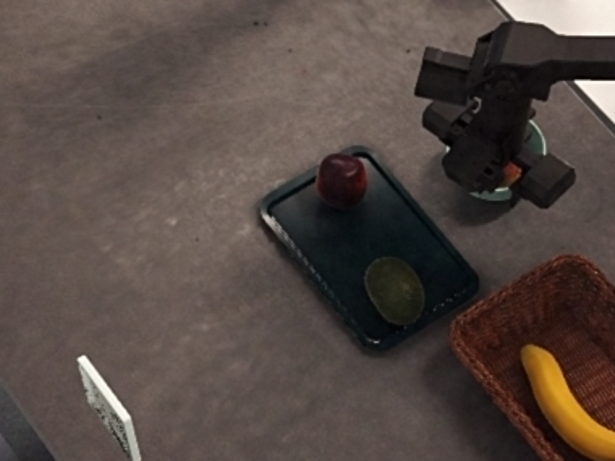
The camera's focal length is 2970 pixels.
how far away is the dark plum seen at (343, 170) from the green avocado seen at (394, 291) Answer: About 0.18m.
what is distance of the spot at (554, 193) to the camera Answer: About 3.38m.
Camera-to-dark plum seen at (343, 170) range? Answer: About 3.57m.
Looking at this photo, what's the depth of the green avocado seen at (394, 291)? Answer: About 3.48m.
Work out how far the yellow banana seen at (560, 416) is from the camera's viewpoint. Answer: About 3.39m.
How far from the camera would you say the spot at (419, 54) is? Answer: About 3.74m.
